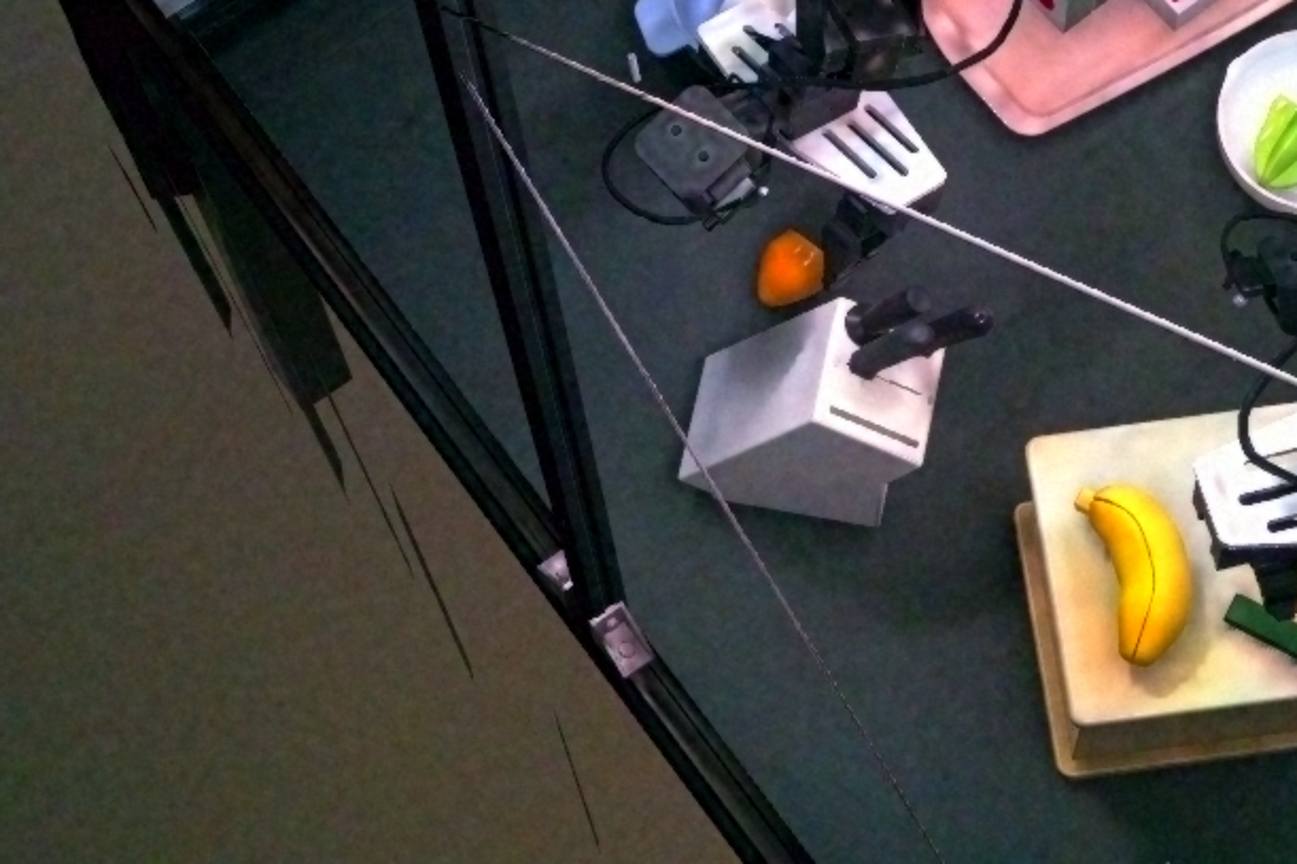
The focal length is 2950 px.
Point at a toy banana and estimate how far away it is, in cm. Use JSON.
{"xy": [1140, 536], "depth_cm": 141.9}
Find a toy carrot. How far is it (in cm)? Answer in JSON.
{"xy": [788, 255], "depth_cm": 160.2}
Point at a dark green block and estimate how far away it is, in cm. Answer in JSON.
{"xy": [1242, 608], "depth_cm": 143.2}
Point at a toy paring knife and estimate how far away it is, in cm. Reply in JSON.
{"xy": [964, 330], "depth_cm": 146.0}
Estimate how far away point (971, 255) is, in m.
1.641
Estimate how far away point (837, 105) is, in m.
1.483
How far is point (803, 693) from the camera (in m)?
1.542
